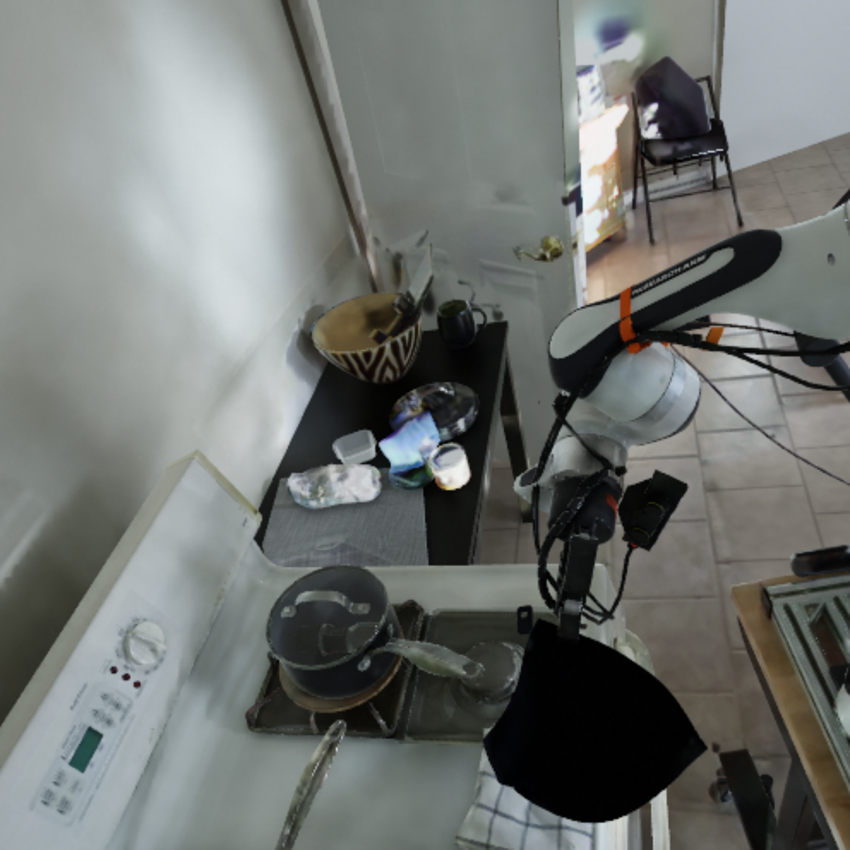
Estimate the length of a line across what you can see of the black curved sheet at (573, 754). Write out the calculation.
Actual size ~ 16.8 cm
Edge pixels: (545, 808), (625, 654)
Size in pixels = sqrt((625 - 545)**2 + (808 - 654)**2) = 174 px
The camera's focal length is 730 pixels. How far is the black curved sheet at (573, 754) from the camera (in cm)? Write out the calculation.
Depth = focal length * actual size / size in pixels = 730 * 16.8 / 174 = 70.5 cm
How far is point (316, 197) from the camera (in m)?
2.051
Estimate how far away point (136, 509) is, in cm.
125.2
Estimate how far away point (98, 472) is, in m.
1.170
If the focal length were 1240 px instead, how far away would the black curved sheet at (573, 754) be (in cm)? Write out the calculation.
Depth = focal length * actual size / size in pixels = 1240 * 16.8 / 174 = 119.7 cm
